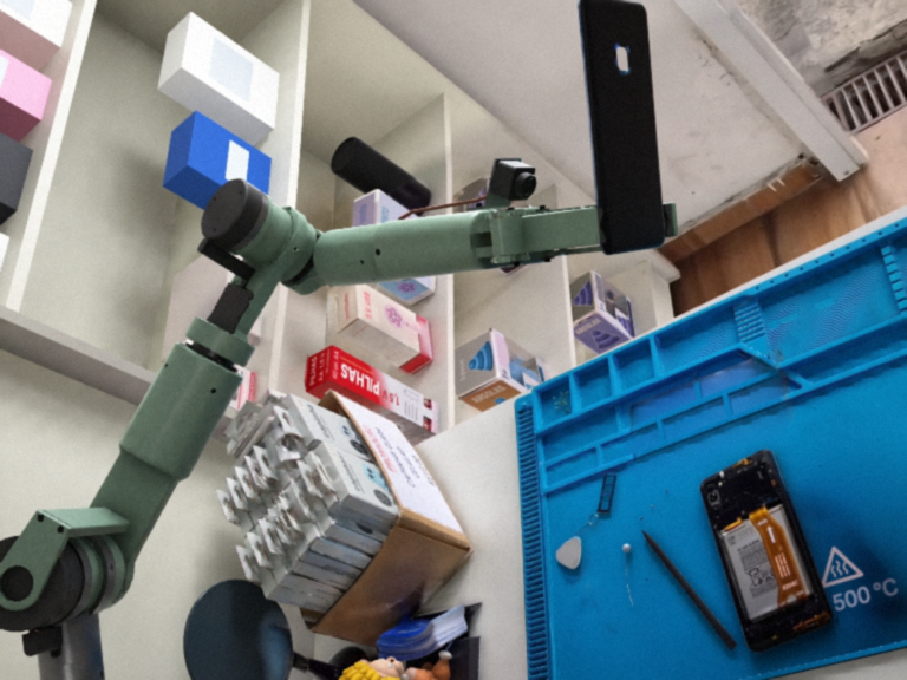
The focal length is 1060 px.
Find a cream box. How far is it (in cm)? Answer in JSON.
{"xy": [386, 324], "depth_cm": 162.8}
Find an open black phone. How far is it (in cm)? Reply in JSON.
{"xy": [775, 554], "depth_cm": 87.2}
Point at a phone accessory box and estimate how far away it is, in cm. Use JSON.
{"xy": [340, 510], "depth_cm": 103.9}
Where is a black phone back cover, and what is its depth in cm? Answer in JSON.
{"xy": [619, 155], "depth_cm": 66.4}
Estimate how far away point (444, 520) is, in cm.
112.2
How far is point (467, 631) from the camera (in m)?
1.082
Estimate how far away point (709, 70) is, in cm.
205.4
